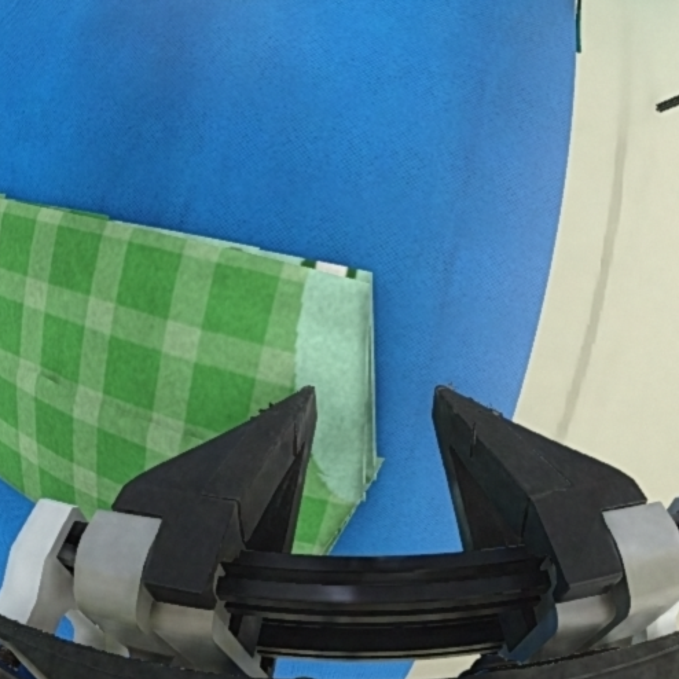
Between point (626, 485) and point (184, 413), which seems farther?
point (184, 413)

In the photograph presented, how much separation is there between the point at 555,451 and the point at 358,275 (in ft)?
0.327

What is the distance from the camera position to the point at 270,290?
0.155m

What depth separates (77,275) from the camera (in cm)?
15.5

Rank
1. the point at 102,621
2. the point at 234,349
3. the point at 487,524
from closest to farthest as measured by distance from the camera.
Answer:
1. the point at 102,621
2. the point at 487,524
3. the point at 234,349

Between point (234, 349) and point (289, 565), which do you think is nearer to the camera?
point (289, 565)

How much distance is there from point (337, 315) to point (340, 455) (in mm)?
55

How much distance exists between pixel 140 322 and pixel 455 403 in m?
0.123

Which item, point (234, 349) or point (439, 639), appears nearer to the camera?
point (439, 639)

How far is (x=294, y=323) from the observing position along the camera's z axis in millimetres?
156

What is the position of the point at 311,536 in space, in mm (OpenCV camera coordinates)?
(-13, 86, 168)

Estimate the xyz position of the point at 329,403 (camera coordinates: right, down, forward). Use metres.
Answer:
(-0.004, 0.025, 0.160)

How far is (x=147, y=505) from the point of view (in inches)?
2.63

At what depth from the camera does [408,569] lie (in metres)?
0.065

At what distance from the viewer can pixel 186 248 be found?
154 millimetres

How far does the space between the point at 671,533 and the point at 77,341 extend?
0.205m

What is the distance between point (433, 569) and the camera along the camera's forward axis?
2.57 inches

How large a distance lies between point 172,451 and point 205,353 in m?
0.045

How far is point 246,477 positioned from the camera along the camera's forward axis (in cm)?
7.6

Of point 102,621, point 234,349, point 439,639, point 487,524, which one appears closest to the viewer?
point 102,621

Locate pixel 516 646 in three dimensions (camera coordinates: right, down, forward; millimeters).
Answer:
(35, 65, 66)

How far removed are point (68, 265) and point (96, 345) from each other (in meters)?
0.038

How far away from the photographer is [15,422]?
0.169 metres
